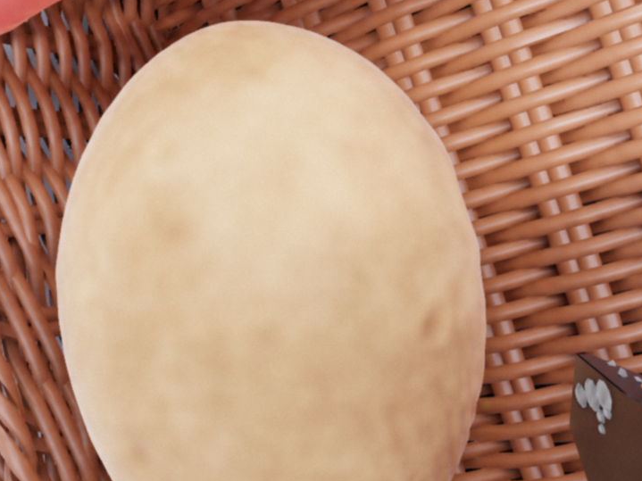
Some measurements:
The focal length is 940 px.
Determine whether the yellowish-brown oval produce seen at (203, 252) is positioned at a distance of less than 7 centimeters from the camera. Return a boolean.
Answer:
False
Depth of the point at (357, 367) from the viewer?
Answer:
12.6 centimeters
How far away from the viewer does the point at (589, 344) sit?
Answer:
16.4 centimeters
